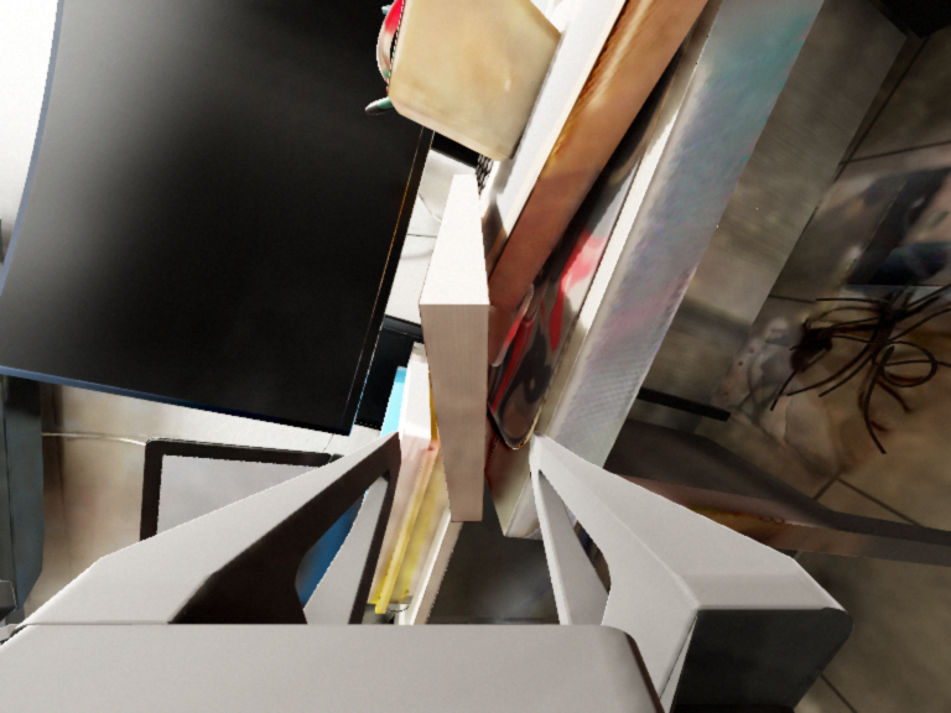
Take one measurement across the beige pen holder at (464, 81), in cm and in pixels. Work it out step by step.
Physical size ~ 12.9 cm
Edge pixels: (381, 29), (539, 91)
Apparent size = sqrt((539 - 381)**2 + (91 - 29)**2) = 170 px
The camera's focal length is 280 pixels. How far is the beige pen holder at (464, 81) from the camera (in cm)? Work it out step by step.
Depth = focal length * physical size / apparent size = 280 * 12.9 / 170 = 21.2 cm
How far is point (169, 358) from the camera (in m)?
0.327
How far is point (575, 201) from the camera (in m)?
0.157
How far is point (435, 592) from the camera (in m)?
0.276
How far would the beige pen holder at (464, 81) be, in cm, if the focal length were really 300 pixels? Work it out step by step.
Depth = focal length * physical size / apparent size = 300 * 12.9 / 170 = 22.8 cm
